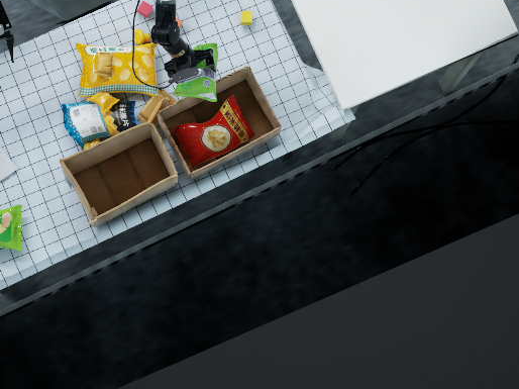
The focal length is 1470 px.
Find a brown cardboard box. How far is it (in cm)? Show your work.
Pixel: (142, 165)
Endpoints: (76, 193), (166, 148)
Size in pixels = sqrt((166 - 76)^2 + (193 - 148)^2) = 101 px
Real size: about 28.8 cm
Distance = focal length * real size / size in pixels = 1470 * 28.8 / 101 = 419.2 cm
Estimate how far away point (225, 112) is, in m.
4.385
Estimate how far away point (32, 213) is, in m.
4.376
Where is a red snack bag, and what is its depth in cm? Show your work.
Pixel: (214, 134)
Endpoints: (182, 148), (243, 116)
Size in pixels = sqrt((243 - 182)^2 + (148 - 116)^2) = 69 px
Real size: about 20.4 cm
Distance = focal length * real size / size in pixels = 1470 * 20.4 / 69 = 434.6 cm
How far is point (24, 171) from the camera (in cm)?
439.9
